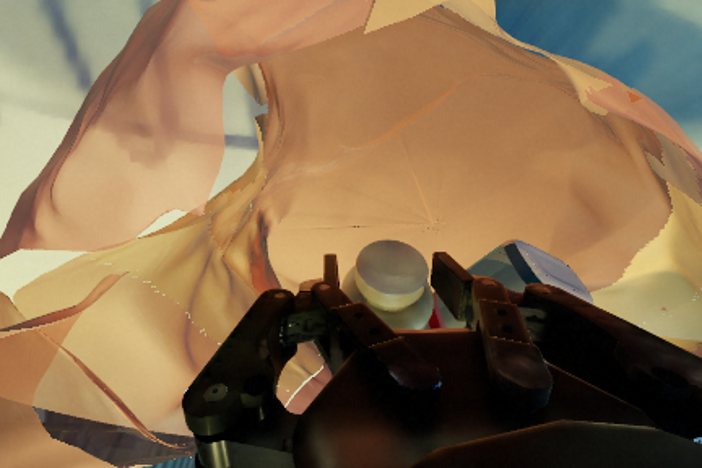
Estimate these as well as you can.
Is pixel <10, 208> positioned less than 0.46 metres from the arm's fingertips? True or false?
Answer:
True.
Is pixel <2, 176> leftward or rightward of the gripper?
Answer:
Left.
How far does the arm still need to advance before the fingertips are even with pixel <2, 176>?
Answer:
0.005 metres.
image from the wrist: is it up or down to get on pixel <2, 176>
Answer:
Up.
